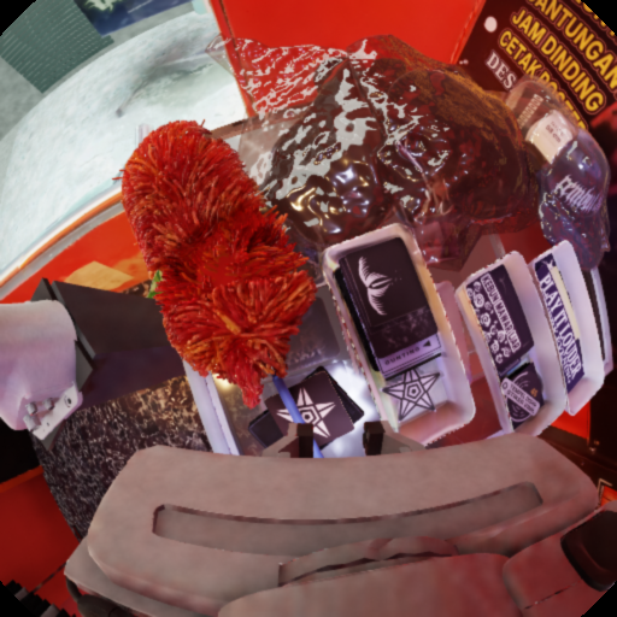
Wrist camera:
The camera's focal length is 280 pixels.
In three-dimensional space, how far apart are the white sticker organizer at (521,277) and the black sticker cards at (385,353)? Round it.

The Euclidean distance from the white sticker organizer at (521,277) to the black sticker cards at (385,353) measures 0.17 m.

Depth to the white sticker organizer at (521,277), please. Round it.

Along the camera's viewing axis, the white sticker organizer at (521,277) is 0.24 m out.

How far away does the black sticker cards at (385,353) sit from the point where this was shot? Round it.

The black sticker cards at (385,353) have a depth from the camera of 0.24 m.

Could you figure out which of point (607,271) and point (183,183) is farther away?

Of the pair point (607,271) and point (183,183), the one farther out is point (607,271).

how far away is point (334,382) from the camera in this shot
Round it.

From the viewpoint of this photo, point (334,382) is 0.26 m away.

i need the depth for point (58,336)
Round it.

The depth of point (58,336) is 0.25 m.

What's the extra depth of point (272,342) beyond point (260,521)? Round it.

Point (272,342) is farther from the camera than point (260,521) by 0.14 m.

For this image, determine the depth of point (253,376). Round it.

From the look of it, point (253,376) is 0.22 m from the camera.

